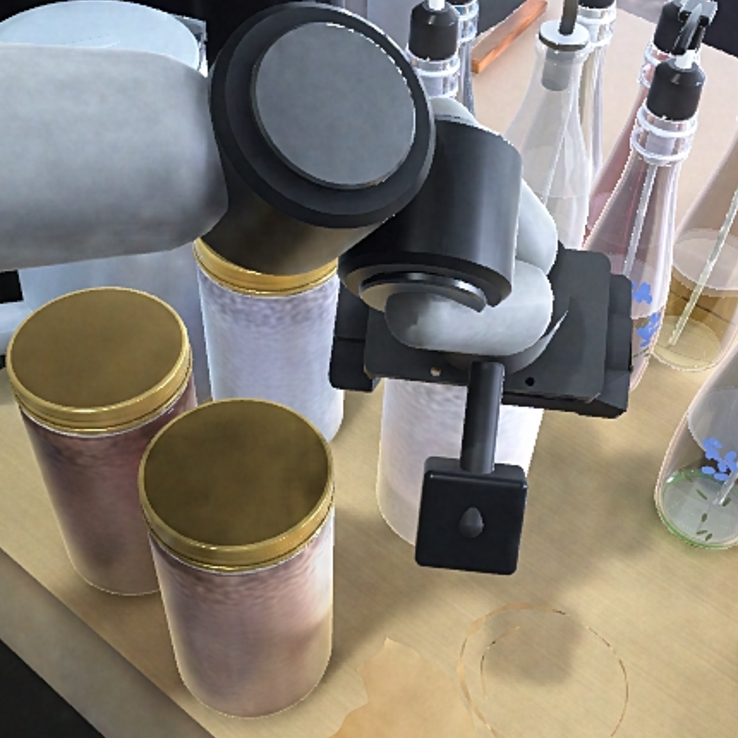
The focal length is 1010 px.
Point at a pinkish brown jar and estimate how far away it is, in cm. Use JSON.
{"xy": [273, 611], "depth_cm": 47.9}
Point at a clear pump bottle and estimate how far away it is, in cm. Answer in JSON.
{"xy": [699, 503], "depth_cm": 62.1}
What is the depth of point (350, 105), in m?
0.267
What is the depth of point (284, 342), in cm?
59.5
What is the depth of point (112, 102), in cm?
24.5
